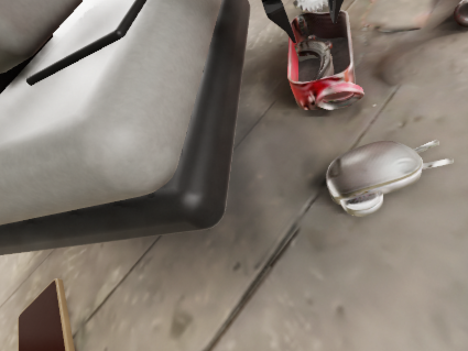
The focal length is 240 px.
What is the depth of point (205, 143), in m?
0.247
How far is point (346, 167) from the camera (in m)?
0.246
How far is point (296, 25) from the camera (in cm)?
41.5
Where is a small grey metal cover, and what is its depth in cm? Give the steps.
Position in the image: (361, 165)
Opposite edges: (369, 143), (399, 190)
Apparent size = √((399 - 369)² + (190 - 143)²) = 56 px
Physical size ≈ 5.6 cm
Distance = focal length · physical size / apparent size = 240 · 5.6 / 56 = 24.0 cm
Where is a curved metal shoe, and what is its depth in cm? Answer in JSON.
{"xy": [308, 50], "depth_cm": 38.5}
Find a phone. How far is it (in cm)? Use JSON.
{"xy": [42, 335], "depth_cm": 31.9}
